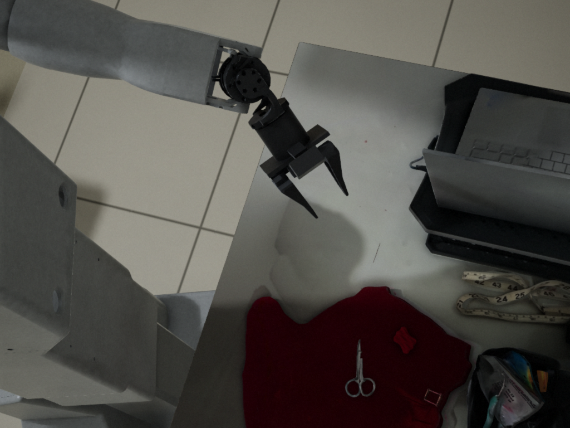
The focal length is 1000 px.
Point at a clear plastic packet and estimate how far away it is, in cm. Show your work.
Pixel: (515, 404)
Endpoints: (498, 357), (523, 421)
Size in the image = √((523 - 498)² + (421 - 357)²) = 69 px
Physical size ≈ 9.9 cm
Distance = focal length × physical size / size in the image = 1000 × 9.9 / 69 = 143.5 cm
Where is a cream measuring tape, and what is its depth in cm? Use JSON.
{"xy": [517, 289], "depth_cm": 152.2}
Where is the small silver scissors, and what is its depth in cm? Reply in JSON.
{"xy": [359, 366], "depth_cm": 152.0}
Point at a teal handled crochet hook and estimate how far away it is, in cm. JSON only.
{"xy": [489, 422], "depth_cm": 139.7}
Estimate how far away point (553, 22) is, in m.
2.485
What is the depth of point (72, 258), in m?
1.119
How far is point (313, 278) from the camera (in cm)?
160.0
